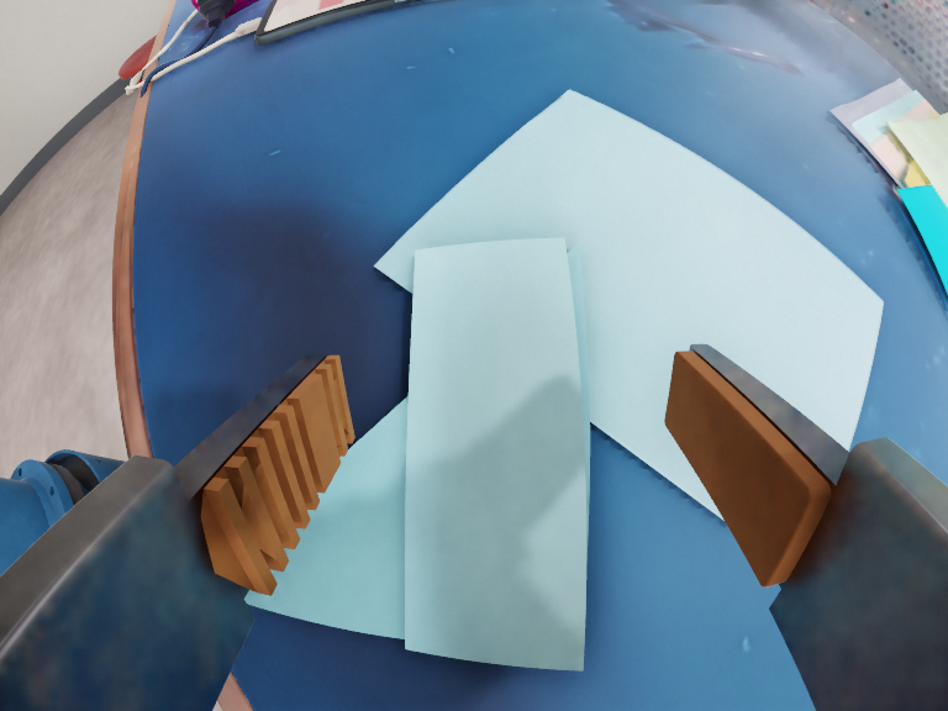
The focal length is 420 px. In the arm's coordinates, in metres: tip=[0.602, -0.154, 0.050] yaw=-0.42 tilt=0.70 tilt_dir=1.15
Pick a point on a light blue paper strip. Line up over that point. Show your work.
Light blue paper strip: pixel (475, 347)
Where the gripper would land: (508, 418)
Gap right in the image ~ -0.007 m
Gap up in the image ~ 0.018 m
Image right, in the arm's axes = (cos(yaw), sin(yaw)) = (cos(-0.42), sin(-0.42)) = (0.913, -0.408)
Image up, in the arm's axes = (-sin(yaw), cos(yaw)) = (0.408, 0.913)
Move = gap right * image right + gap up * image up = -0.007 * (0.913, -0.408) + 0.018 * (0.408, 0.913) = (0.001, 0.019) m
Target = tip + move = (0.602, -0.154) + (0.001, 0.019) = (0.603, -0.135) m
Length of the move = sqrt(0.001**2 + 0.019**2) = 0.019 m
Lined up to begin with (within 0.02 m)? 0.019 < 0.02, so yes
